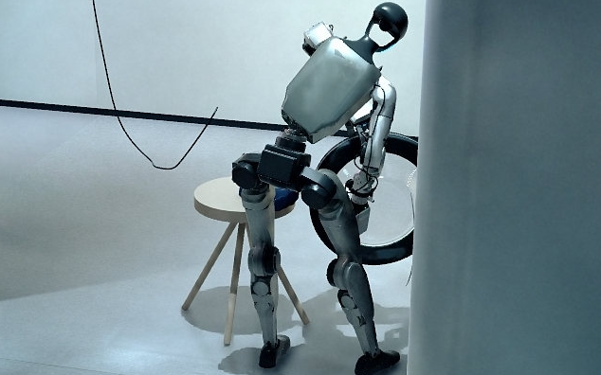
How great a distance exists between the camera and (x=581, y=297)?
385.0 centimetres

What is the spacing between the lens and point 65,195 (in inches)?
230.15

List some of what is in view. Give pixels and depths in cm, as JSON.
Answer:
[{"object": "stool", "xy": [209, 199], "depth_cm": 454.2}]

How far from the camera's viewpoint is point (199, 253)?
5281 millimetres

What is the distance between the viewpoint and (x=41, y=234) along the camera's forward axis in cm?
544.1

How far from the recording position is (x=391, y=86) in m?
4.082

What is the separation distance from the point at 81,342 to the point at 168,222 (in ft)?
3.579

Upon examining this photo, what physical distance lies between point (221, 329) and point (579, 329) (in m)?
1.322

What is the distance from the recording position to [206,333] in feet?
15.221

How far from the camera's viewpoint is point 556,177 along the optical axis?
12.306 ft

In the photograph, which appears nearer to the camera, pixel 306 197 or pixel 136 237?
pixel 306 197

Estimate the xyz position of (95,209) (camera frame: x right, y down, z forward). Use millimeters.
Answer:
(-849, 92, 5696)

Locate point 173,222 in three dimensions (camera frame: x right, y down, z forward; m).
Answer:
(-0.513, 0.140, 5.578)

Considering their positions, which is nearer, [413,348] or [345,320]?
[413,348]

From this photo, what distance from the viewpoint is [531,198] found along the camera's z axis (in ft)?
12.434

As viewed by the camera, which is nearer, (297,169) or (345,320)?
(297,169)

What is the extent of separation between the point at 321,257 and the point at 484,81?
169.4 centimetres

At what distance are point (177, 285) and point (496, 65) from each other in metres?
1.769
